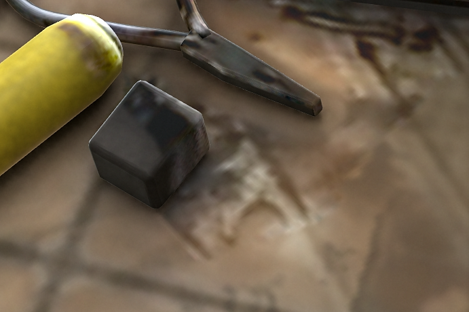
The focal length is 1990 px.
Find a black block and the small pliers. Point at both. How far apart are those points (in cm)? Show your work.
Black block: pixel (159, 131), depth ≈ 57.4 cm
Small pliers: pixel (218, 53), depth ≈ 59.8 cm
Difference in the image plane ≈ 3.0 cm
Depth difference = 59.8 - 57.4 = 2.4 cm
Straight-line distance = √(difference in the image plane² + depth difference²) = √(3.0² + 2.4²) = 3.8 cm
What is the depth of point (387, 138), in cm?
58.5
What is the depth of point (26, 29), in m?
0.62
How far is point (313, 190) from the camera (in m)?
0.58
